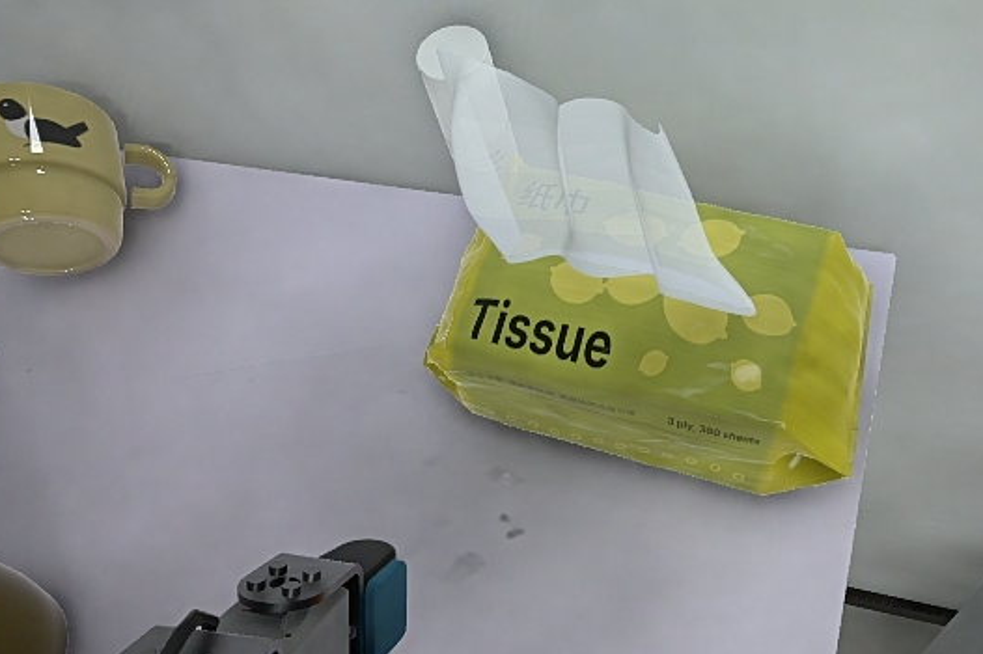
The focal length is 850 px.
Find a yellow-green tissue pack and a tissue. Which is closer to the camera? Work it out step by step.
Yellow-green tissue pack: at (620, 399), depth ≈ 35.5 cm
Tissue: at (622, 174), depth ≈ 30.7 cm
Comparison: 30.7 < 35.5
Closer to the camera: tissue
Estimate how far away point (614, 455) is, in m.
0.409
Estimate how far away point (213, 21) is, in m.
0.418
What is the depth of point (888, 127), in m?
0.369
